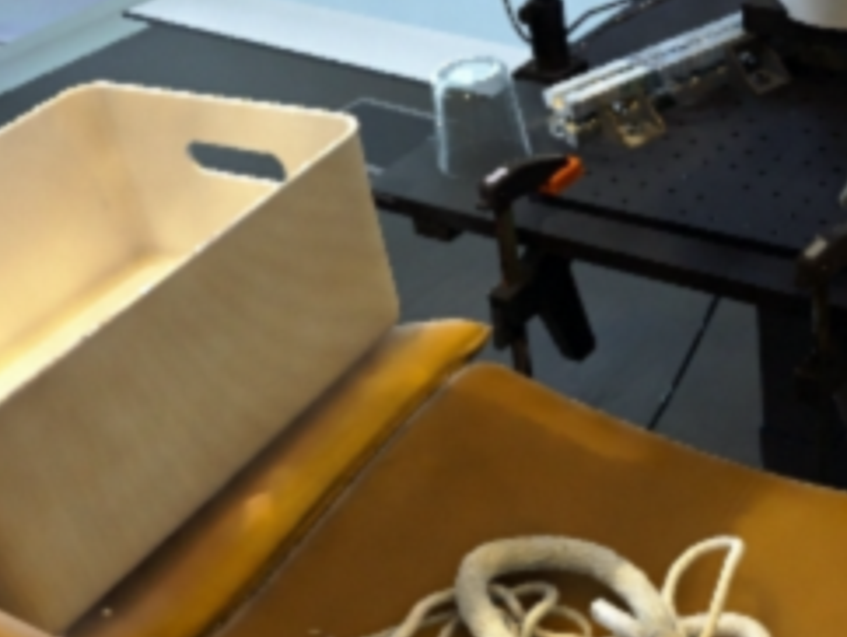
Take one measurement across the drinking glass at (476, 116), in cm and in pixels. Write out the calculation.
Actual span ≈ 6.9 cm
Edges: (434, 127), (517, 106)
Apparent span = √((517 − 434)² + (127 − 106)²) = 86 px
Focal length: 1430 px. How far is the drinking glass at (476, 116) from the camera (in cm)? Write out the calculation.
Depth = focal length × actual span / apparent span = 1430 × 6.9 / 86 = 114.7 cm
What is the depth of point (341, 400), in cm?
96.8
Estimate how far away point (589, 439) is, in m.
0.945
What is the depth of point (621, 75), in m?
1.169
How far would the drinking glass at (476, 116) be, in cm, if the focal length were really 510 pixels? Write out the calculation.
Depth = focal length × actual span / apparent span = 510 × 6.9 / 86 = 40.9 cm
